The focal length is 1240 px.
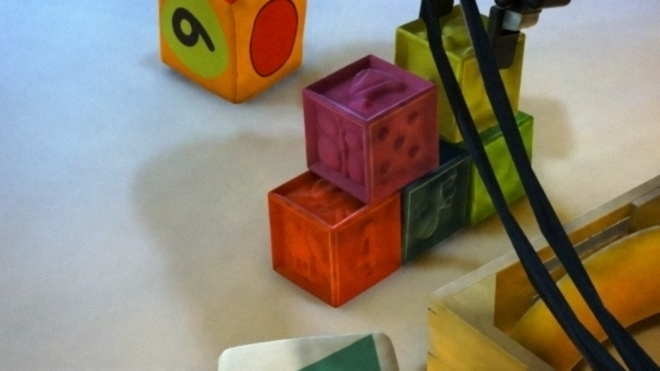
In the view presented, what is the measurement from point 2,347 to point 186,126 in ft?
0.798

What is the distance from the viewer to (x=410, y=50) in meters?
0.710

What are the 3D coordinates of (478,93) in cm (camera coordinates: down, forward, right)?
(-5.3, 70.3, 8.4)

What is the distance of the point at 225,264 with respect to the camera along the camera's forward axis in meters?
0.721

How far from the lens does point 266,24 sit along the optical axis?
0.869 metres

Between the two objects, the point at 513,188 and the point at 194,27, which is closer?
the point at 513,188

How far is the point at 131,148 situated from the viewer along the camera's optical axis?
0.835 metres

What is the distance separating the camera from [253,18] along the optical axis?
2.806 ft

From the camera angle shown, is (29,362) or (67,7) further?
(67,7)

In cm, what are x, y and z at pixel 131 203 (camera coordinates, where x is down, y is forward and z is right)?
(1.2, 77.8, -12.5)

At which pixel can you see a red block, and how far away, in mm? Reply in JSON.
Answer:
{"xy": [314, 240], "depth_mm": 674}

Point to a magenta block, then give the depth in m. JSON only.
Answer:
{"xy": [372, 137], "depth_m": 0.654}

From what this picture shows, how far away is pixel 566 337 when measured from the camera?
1.979ft

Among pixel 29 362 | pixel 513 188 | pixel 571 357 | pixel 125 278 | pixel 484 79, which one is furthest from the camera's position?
pixel 513 188

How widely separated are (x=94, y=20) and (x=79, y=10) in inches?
0.99

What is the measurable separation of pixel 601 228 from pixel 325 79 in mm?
169

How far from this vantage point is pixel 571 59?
0.920 m

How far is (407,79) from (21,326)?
0.828ft

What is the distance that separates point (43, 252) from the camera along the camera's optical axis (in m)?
0.738
